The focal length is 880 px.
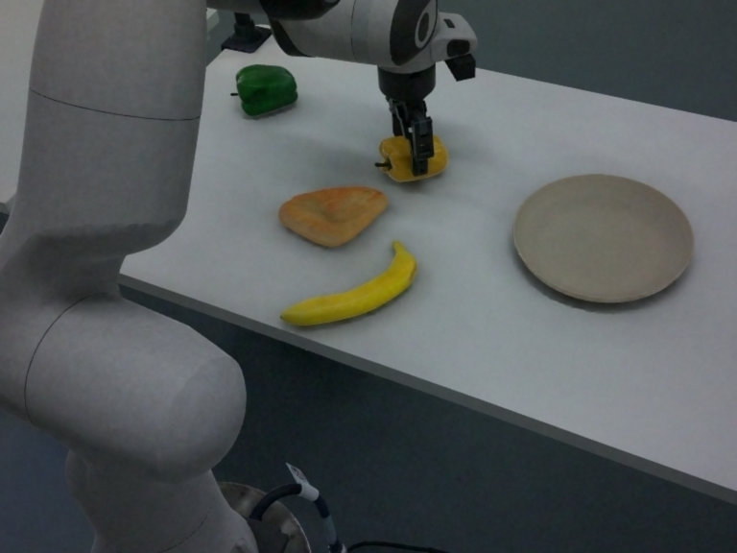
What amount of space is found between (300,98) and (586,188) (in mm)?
484

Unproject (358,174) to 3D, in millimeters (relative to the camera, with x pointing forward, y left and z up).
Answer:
(1262, 14, 146)

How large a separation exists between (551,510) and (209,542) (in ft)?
3.670

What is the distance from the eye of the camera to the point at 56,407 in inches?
22.93

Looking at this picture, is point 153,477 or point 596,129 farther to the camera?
point 596,129

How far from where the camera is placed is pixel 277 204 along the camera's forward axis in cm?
123.2

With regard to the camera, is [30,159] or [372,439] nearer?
[30,159]

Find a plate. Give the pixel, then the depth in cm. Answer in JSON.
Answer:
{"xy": [622, 223], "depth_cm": 114.6}

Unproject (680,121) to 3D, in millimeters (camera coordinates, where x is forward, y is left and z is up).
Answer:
(1286, -456, 226)

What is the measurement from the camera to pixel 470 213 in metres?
1.188

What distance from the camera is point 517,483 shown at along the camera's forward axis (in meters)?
1.798

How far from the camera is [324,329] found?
1.069 metres

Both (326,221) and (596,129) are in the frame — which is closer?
(326,221)

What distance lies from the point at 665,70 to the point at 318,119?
5.691 feet

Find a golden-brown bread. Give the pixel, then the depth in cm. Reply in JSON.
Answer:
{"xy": [326, 214], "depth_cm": 116.0}

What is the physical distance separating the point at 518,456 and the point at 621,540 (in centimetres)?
26.0

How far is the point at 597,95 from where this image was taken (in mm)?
1344

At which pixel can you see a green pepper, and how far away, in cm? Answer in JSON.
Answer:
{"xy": [273, 88], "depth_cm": 133.4}

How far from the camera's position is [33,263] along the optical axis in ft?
1.893

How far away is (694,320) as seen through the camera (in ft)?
3.393

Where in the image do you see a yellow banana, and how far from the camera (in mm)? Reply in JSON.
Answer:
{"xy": [392, 276], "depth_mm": 1077}
